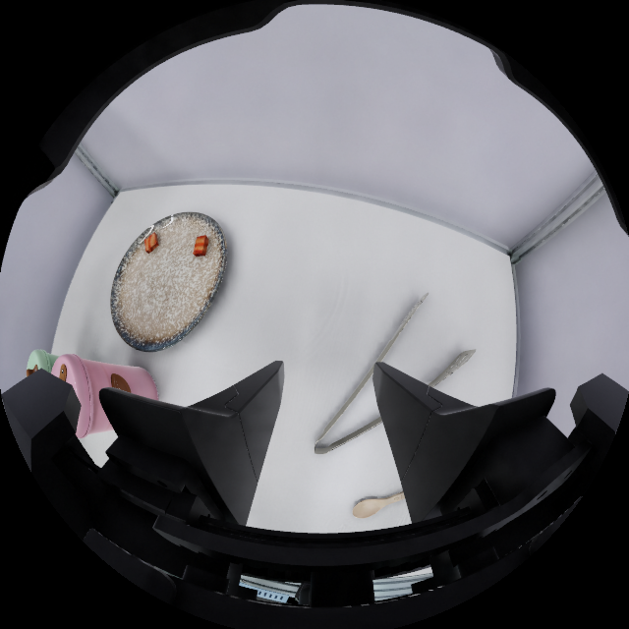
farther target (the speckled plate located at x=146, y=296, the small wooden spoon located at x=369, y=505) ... the speckled plate
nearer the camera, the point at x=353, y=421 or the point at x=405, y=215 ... the point at x=353, y=421
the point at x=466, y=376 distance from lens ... 29.4 centimeters
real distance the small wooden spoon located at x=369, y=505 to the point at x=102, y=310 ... 63.2 centimeters
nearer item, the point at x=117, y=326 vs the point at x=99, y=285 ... the point at x=117, y=326
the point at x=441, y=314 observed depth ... 32.2 centimeters
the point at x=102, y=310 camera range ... 33.7 centimeters
